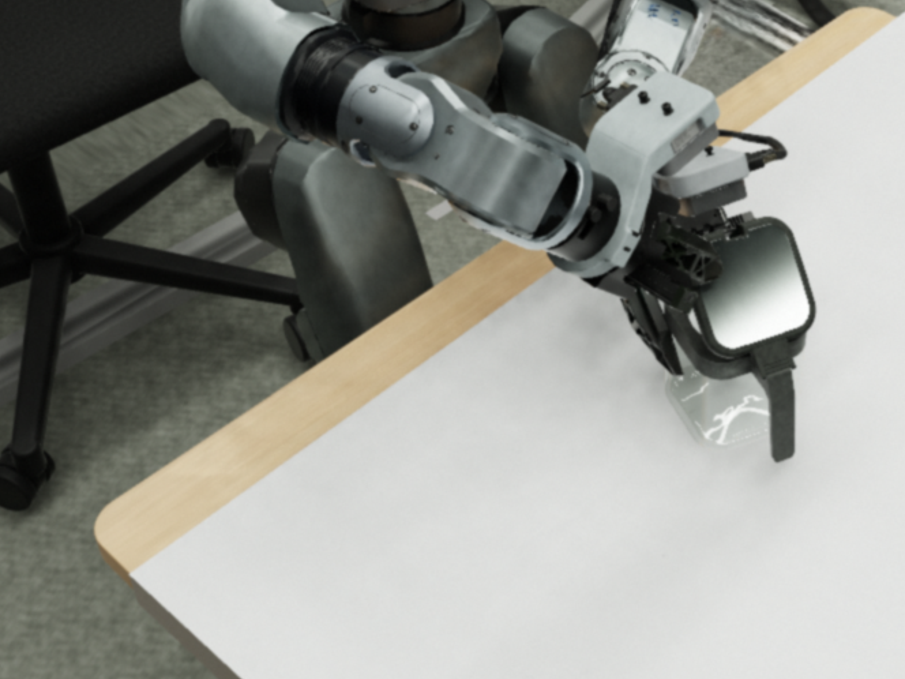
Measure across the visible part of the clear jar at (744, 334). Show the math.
True size ≈ 8.4 cm
Edge pixels: (667, 322), (805, 344)
Size in pixels = √((805 − 667)² + (344 − 322)²) = 140 px
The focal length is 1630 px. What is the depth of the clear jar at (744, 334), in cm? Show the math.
Distance from the camera = focal length × true size / size in pixels = 1630 × 8.4 / 140 = 97.8 cm
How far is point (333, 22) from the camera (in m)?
0.878
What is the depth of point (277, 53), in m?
0.862
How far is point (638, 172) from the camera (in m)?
0.853
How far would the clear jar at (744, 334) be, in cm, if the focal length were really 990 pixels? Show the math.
Distance from the camera = focal length × true size / size in pixels = 990 × 8.4 / 140 = 59.4 cm
